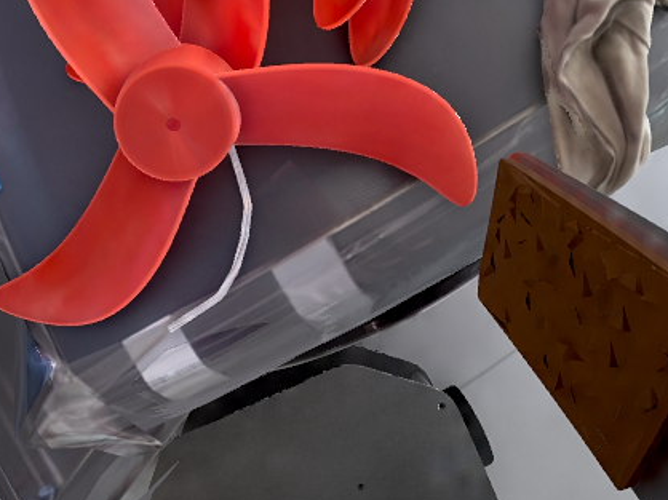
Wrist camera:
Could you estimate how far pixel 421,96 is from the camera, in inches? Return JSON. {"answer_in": 11.6}
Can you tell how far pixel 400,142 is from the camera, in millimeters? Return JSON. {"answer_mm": 314}
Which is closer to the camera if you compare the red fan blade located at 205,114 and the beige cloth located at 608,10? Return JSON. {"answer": "red fan blade"}
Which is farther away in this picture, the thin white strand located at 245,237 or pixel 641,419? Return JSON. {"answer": "thin white strand located at 245,237"}
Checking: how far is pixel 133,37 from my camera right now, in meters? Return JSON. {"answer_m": 0.259}
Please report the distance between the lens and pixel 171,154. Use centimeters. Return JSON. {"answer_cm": 27.7}
